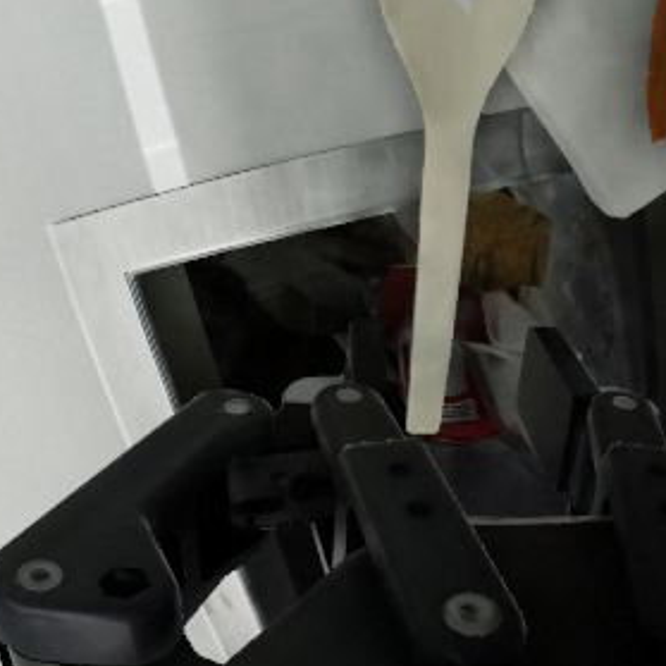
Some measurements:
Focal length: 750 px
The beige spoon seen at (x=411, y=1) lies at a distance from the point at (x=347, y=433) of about 4.1 inches.
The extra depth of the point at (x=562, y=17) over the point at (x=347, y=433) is 1.9 inches.
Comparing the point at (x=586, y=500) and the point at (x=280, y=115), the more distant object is the point at (x=280, y=115).
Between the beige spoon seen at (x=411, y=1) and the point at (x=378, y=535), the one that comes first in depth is the point at (x=378, y=535).
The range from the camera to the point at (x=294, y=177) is 6.9 inches.
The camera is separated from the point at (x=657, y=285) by 9.3 inches.
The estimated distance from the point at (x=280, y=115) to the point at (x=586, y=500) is 4.3 inches.
